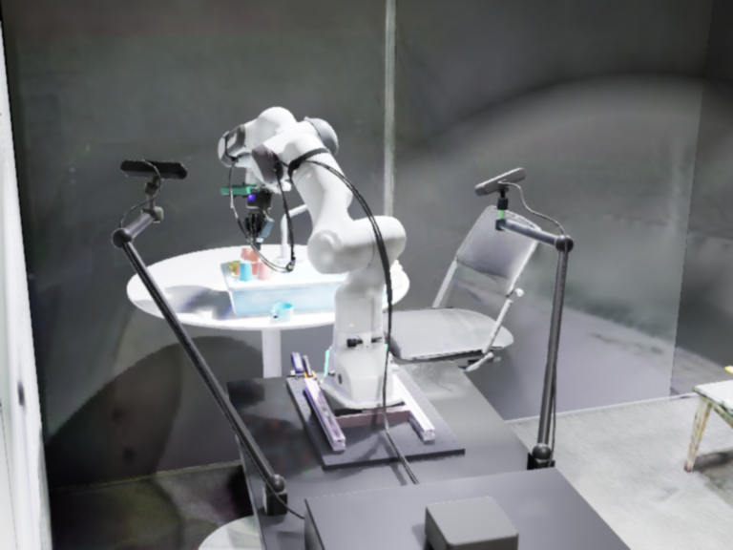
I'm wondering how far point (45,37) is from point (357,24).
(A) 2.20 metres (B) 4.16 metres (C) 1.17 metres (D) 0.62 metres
(C)
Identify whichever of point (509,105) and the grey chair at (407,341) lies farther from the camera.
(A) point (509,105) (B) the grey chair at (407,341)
(A)
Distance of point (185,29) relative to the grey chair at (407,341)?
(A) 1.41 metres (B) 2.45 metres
(A)
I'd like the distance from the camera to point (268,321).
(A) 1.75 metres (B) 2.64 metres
(B)
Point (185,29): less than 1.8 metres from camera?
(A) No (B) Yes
(A)
